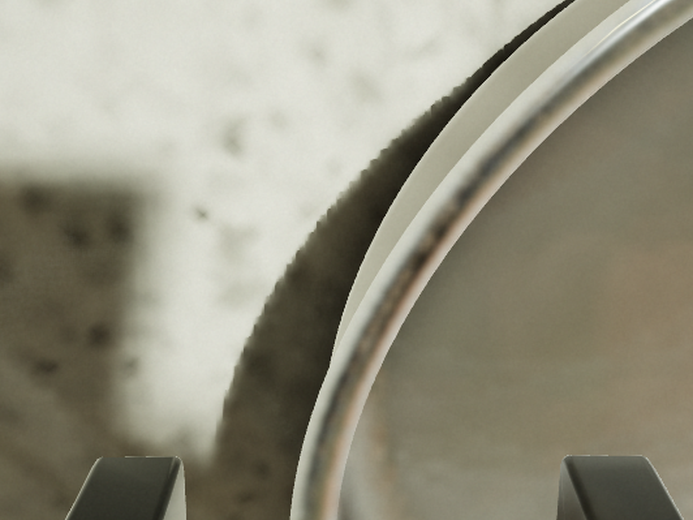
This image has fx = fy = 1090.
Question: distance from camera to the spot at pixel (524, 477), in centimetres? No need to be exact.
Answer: 14 centimetres, roughly.

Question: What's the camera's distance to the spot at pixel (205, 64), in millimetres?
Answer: The camera is 105 millimetres from the spot at pixel (205, 64).

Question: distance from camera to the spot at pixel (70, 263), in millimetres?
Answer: Depth: 113 millimetres.

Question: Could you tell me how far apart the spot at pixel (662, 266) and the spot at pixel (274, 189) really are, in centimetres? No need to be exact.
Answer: About 5 centimetres.

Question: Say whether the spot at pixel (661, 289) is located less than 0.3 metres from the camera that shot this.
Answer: Yes

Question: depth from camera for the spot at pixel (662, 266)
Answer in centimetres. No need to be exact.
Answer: Close to 13 centimetres.

